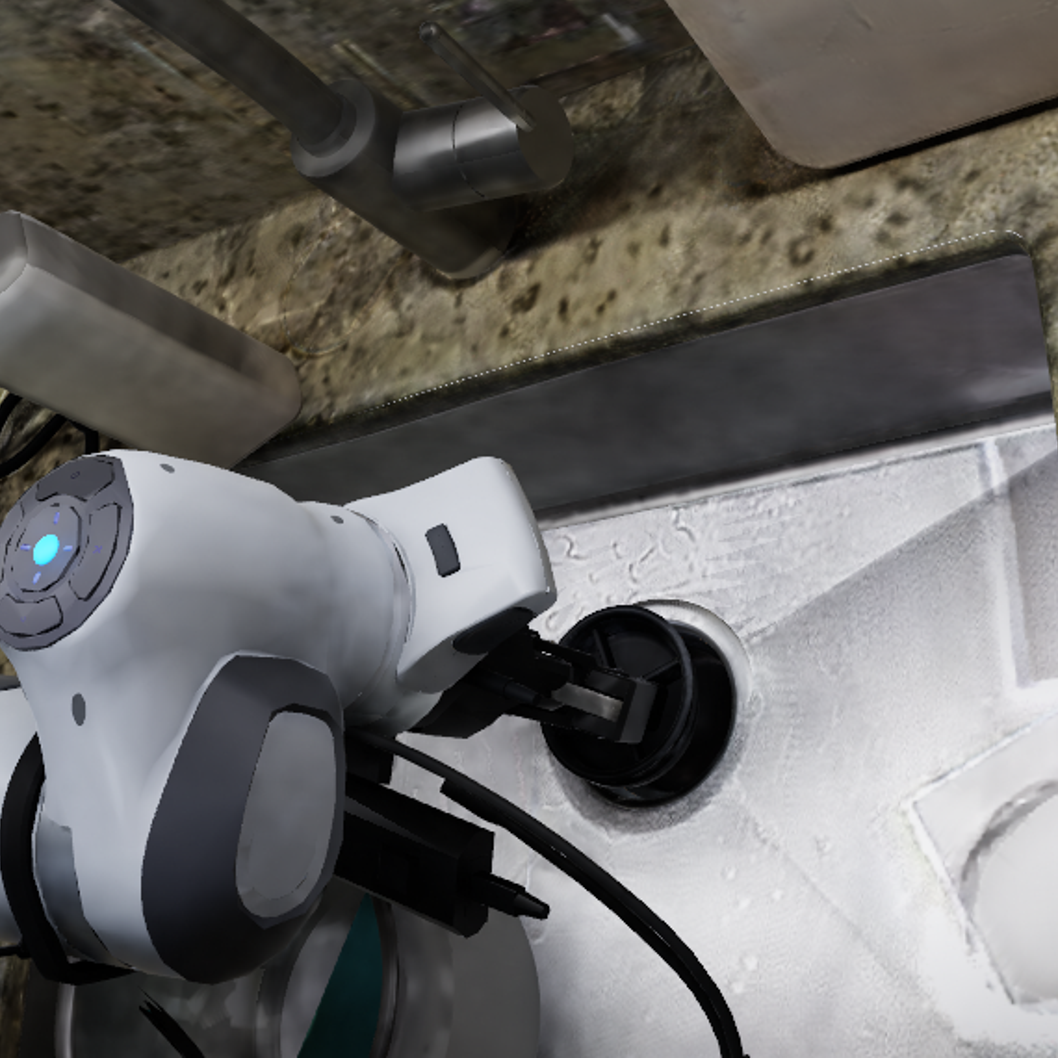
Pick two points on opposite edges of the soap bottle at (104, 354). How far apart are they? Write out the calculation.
Physical size ≈ 7.2 cm
Endpoints: (69, 419), (146, 279)
Apparent size = √((146 − 69)² + (419 − 279)²) = 160 px
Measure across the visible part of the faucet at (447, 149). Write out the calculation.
Physical size ≈ 8.9 cm
Endpoints: (344, 79), (513, 194)
Apparent size = √((513 − 344)² + (194 − 79)²) = 204 px
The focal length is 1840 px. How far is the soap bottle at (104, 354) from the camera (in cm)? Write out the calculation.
Depth = focal length × physical size / apparent size = 1840 × 7.2 / 160 = 82.8 cm
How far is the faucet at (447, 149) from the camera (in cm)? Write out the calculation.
Depth = focal length × physical size / apparent size = 1840 × 8.9 / 204 = 80.3 cm
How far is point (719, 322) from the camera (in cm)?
75.9
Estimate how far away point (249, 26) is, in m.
0.718
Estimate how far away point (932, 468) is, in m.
0.844
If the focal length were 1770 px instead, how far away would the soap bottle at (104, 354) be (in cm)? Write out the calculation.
Depth = focal length × physical size / apparent size = 1770 × 7.2 / 160 = 79.7 cm
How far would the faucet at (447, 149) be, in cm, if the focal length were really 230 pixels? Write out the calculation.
Depth = focal length × physical size / apparent size = 230 × 8.9 / 204 = 10.0 cm
